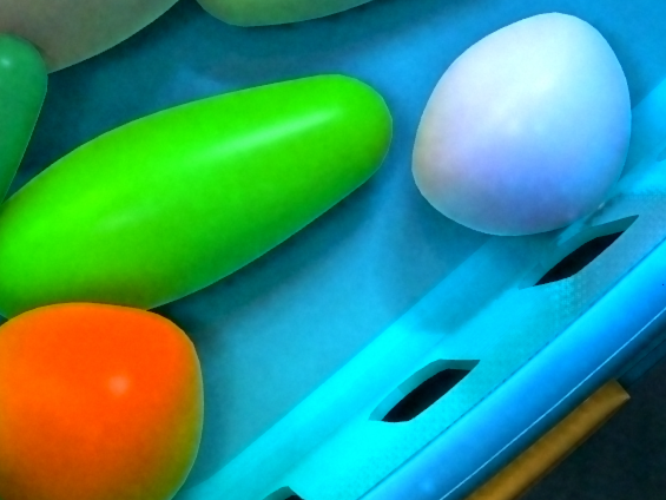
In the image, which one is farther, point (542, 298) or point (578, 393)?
point (542, 298)

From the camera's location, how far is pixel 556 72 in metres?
0.543

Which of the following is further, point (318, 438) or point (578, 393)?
point (318, 438)

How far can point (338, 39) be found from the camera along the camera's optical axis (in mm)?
585

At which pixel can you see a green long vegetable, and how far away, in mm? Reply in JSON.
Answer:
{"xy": [173, 171], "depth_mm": 552}

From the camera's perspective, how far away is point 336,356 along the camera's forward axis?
0.573 metres

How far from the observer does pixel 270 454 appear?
56.9 cm

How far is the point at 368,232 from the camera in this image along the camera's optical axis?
1.895 feet

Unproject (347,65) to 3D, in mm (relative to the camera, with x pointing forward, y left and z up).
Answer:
(584, -2, 32)

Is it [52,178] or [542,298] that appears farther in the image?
[52,178]

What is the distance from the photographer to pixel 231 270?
0.563m

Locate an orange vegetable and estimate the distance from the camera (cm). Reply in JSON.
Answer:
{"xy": [131, 383], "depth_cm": 53.3}

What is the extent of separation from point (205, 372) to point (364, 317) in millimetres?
28

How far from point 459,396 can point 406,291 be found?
0.348ft

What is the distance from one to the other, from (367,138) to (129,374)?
59mm

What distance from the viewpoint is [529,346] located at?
0.458 metres

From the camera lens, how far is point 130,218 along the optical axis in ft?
1.806

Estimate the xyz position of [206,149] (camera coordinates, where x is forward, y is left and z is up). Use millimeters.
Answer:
(553, 21, 16)

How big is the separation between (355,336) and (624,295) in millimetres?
136
